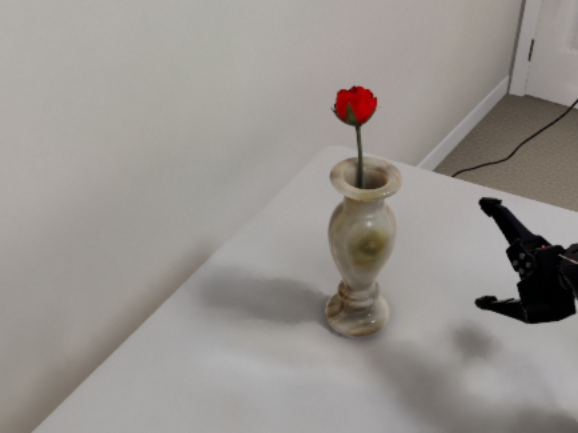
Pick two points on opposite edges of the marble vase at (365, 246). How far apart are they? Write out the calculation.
Actual size: about 6.8 cm
Edge pixels: (329, 245), (394, 247)
Size in pixels = sqrt((394 - 329)^2 + (247 - 245)^2) = 65 px
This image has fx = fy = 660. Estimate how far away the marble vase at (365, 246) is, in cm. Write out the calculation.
Distance from the camera = focal length * actual size / size in pixels = 660 * 6.8 / 65 = 69.0 cm
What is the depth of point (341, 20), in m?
1.555
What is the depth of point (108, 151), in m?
1.049
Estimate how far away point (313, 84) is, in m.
1.537
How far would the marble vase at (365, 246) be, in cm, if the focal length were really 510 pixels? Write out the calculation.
Distance from the camera = focal length * actual size / size in pixels = 510 * 6.8 / 65 = 53.4 cm
